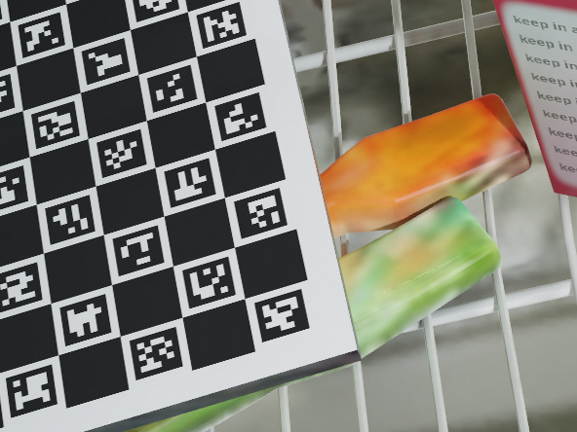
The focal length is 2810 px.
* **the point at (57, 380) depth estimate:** 853 mm
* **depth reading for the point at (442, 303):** 894 mm
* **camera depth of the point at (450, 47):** 1182 mm
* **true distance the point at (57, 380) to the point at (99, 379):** 14 mm
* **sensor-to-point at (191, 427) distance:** 885 mm
